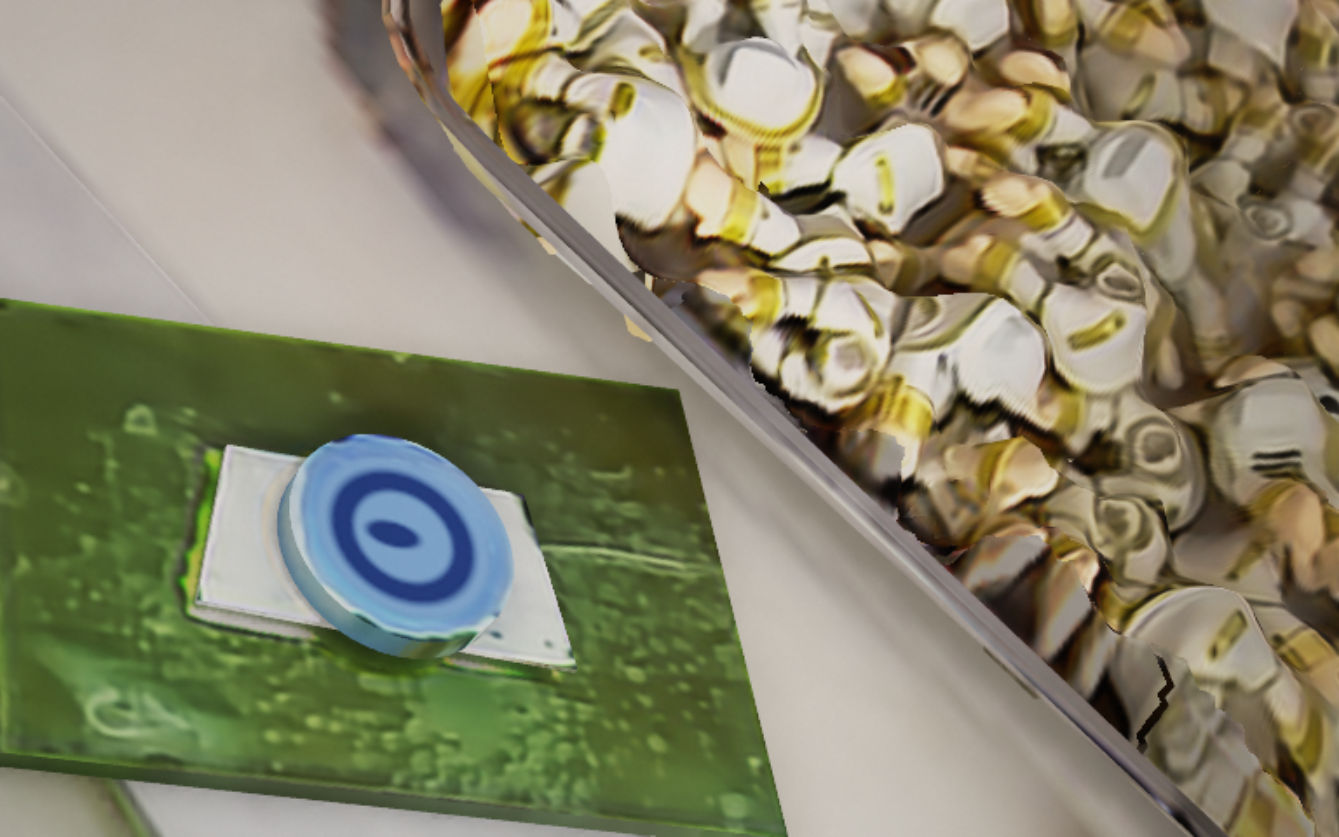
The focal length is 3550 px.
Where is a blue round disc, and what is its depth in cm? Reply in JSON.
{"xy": [441, 551], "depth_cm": 41.8}
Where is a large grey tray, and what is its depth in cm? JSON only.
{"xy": [398, 16], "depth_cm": 45.3}
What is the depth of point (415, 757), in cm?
40.8
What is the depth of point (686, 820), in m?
0.424
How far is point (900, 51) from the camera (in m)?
0.497
